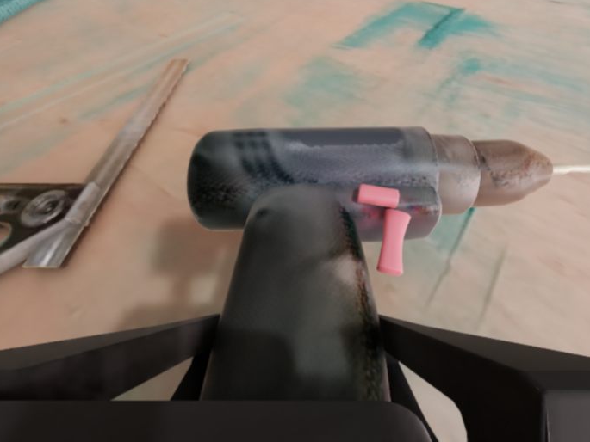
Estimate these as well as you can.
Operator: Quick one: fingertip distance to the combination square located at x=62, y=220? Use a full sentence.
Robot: The distance from the fingertips to the combination square located at x=62, y=220 is 0.219 metres.
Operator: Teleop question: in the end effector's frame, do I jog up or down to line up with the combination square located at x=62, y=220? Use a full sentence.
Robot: For pointing at the combination square located at x=62, y=220, the required vertical shift in the end effector's frame is up.
